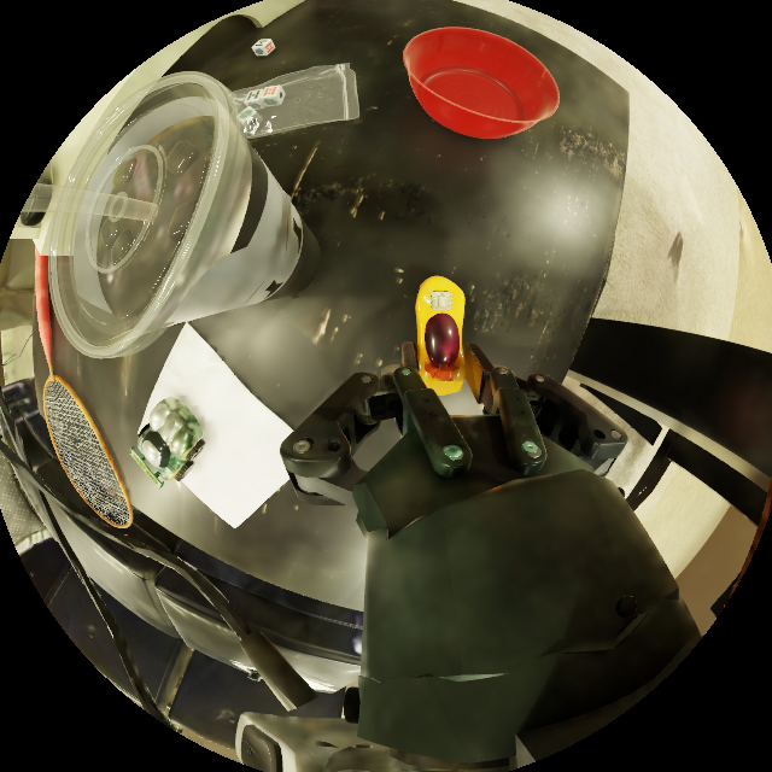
- To get the red bowl @ column 485, row 87 straight ahead of the gripper, up or down in its camera view?
- Up
- Along the gripper frame's vertical axis, how far is the clear small bag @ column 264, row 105 from where the gripper points?
- 7.9 inches up
- hmm, the red bowl @ column 485, row 87... left of my hand or right?
- Right
- How far away along the pointing direction is the clear small bag from the gripper fingertips?
- About 2.6 inches
- How far should I advance the hand so its fingertips are level with the red bowl @ column 485, row 87?
- About 3.6 inches
